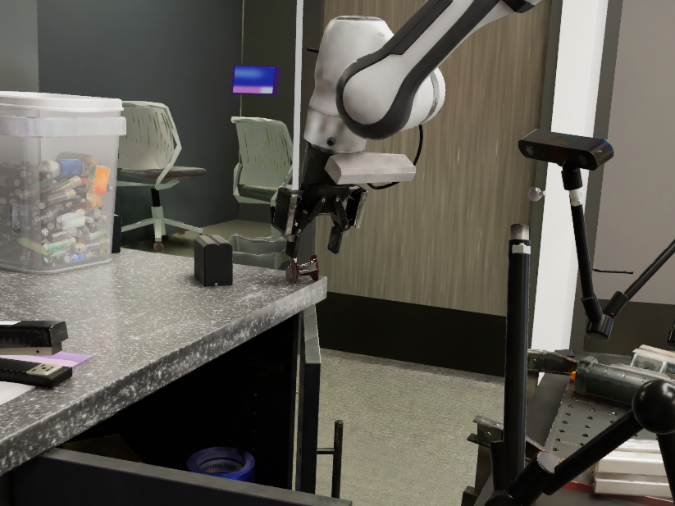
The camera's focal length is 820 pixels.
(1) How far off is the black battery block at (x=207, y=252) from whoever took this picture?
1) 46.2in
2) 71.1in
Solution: 1) 46.2in
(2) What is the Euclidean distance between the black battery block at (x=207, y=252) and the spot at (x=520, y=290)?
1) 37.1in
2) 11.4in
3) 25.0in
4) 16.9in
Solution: 3) 25.0in
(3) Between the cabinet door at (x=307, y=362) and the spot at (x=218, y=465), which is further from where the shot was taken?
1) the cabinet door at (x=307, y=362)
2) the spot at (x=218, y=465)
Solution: 2) the spot at (x=218, y=465)
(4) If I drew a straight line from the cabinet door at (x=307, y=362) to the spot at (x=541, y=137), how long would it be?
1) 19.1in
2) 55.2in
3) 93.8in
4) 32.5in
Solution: 1) 19.1in
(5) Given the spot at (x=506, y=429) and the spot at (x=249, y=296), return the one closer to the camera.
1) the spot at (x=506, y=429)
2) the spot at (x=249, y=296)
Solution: 1) the spot at (x=506, y=429)
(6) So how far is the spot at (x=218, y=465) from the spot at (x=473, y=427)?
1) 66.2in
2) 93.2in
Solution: 1) 66.2in
